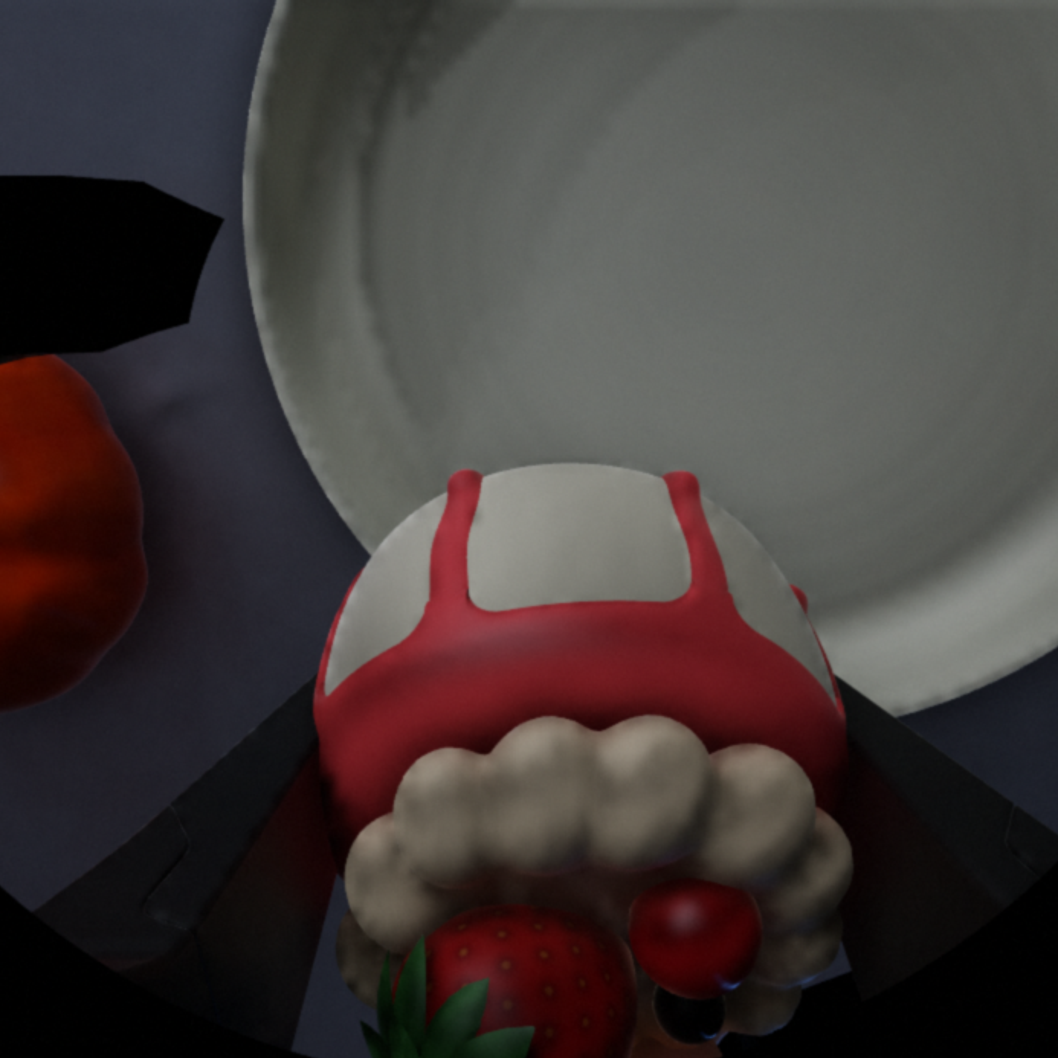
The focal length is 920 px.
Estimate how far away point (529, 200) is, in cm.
19.4
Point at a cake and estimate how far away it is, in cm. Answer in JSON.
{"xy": [619, 848], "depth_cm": 8.3}
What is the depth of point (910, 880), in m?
0.09
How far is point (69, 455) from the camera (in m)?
0.17
